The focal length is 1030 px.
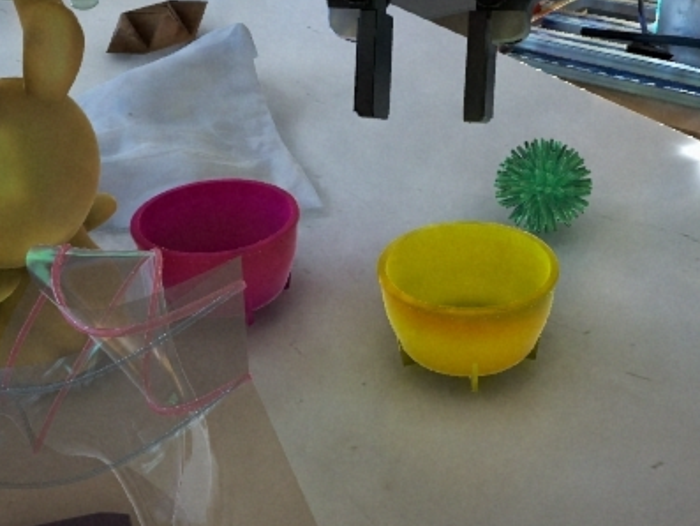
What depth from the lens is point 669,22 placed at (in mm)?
1045

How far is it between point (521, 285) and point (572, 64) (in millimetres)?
802

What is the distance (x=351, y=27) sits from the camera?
0.363 meters

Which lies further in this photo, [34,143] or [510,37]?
[510,37]

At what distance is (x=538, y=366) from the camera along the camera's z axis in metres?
0.344

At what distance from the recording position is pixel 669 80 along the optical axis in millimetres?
1027

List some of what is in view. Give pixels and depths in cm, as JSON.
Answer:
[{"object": "yellow bowl", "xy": [482, 281], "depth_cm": 36.5}, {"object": "green spiky ball", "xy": [538, 179], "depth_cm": 40.4}, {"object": "yellow bunny toy", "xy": [18, 135], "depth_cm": 30.7}]

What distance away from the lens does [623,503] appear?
286 millimetres

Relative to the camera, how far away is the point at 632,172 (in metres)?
0.466

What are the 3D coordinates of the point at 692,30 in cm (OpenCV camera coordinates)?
(34.2, -23.2, 101.1)

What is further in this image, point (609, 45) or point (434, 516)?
point (609, 45)

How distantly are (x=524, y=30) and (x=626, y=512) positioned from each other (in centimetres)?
16.2

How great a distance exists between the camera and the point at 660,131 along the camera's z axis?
19.83 inches

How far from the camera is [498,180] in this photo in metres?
0.416

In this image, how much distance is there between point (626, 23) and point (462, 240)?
0.865 metres

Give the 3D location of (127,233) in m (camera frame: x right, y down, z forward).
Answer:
(-0.089, -0.012, 0.426)

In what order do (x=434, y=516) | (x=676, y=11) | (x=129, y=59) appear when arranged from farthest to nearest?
1. (x=676, y=11)
2. (x=129, y=59)
3. (x=434, y=516)

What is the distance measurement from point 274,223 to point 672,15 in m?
0.773
